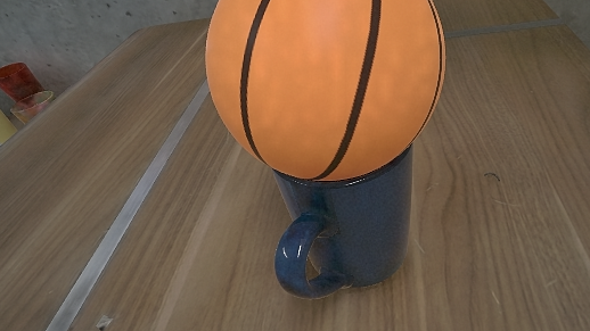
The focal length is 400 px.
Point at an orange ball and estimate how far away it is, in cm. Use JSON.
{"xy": [297, 27], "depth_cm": 14.5}
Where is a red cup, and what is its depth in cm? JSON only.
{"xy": [17, 88], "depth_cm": 86.5}
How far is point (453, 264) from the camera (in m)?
0.273
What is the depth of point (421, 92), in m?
0.165
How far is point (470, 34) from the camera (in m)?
0.543
